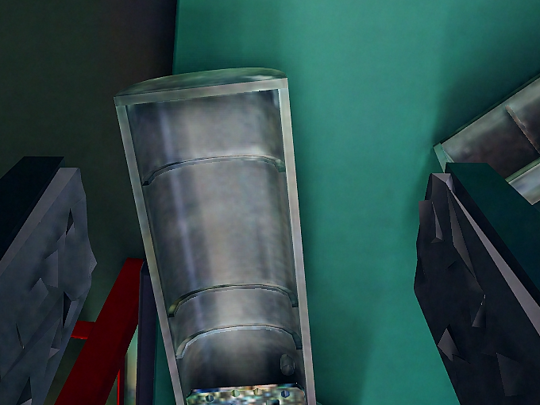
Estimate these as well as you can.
How far off is the surface at (x=356, y=90) from the surface at (x=511, y=59) in m? Leave out the unit.
0.034
From where this photo was taken, how far away is the surface at (x=200, y=19) in m? Leave out the unit.
0.139
Which is the more faraway one, the surface at (x=363, y=279) or the surface at (x=511, y=59)?
surface at (x=363, y=279)
the surface at (x=67, y=373) further than 3 m from cam
Answer yes or no.
No.
How far is the surface at (x=52, y=171) from me, looking through this camera in m? Leave out the unit.
0.066
The surface at (x=356, y=90) is how far from the camera in m? Leave out the unit.
0.146
What distance is there between the surface at (x=363, y=279) and the surface at (x=389, y=190) in m? Leave out the unit.
0.026
